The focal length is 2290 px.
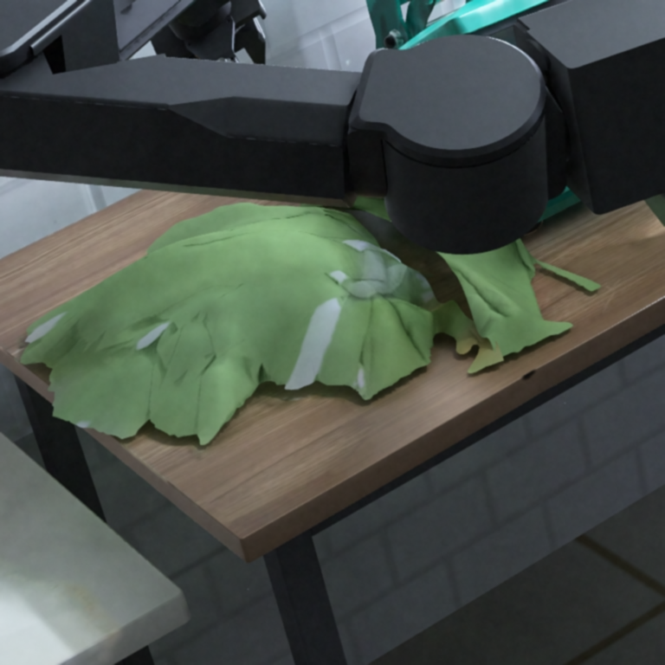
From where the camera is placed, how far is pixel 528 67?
1594 millimetres

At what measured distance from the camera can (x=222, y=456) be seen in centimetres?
191.6

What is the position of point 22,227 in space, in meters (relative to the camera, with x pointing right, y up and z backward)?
(-0.320, 0.109, -2.366)

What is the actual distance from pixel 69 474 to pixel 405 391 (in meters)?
0.550

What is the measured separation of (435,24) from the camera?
2.071m

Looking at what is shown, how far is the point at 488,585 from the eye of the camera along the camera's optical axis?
2.922 metres

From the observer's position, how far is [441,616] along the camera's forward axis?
9.496 ft

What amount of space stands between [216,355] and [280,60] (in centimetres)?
57.8

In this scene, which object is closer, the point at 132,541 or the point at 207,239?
the point at 207,239

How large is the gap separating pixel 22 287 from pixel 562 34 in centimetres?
81.1

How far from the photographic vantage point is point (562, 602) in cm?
287.3

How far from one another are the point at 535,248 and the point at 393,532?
0.785m

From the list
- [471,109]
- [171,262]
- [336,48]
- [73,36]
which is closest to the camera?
[471,109]

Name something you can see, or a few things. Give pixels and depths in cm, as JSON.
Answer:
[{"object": "green fabric garment", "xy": [509, 312], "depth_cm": 196.2}]

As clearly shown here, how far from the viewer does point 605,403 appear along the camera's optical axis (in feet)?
9.602

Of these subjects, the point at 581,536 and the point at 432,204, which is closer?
the point at 432,204

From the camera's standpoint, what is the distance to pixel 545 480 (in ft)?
9.560

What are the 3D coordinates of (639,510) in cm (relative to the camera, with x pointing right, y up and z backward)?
(40.2, -23.3, -299.9)
